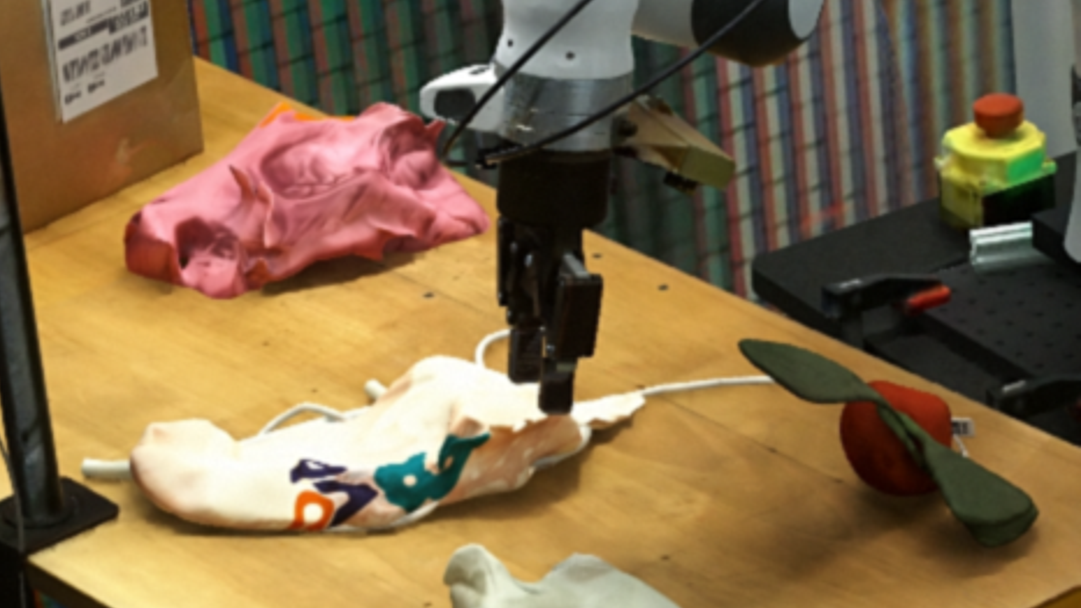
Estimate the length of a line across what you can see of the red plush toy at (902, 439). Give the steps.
Actual span ≈ 21.8 cm
Endpoints: (744, 356), (1039, 512)
Apparent span = √((1039 - 744)² + (512 - 356)²) = 334 px
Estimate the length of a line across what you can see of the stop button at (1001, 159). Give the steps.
Actual span ≈ 9.1 cm
Endpoints: (937, 177), (1045, 148)
Apparent span = √((1045 - 937)² + (177 - 148)²) = 112 px
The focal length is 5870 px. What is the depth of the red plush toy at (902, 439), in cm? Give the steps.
Depth = focal length × actual span / apparent span = 5870 × 21.8 / 334 = 383.1 cm
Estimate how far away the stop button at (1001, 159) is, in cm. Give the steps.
Depth = focal length × actual span / apparent span = 5870 × 9.1 / 112 = 476.9 cm
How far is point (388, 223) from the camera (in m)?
4.345
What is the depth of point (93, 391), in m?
4.224
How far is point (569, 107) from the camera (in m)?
3.703
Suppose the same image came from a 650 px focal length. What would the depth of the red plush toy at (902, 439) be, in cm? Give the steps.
Depth = focal length × actual span / apparent span = 650 × 21.8 / 334 = 42.4 cm
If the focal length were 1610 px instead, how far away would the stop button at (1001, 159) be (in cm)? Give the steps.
Depth = focal length × actual span / apparent span = 1610 × 9.1 / 112 = 130.8 cm
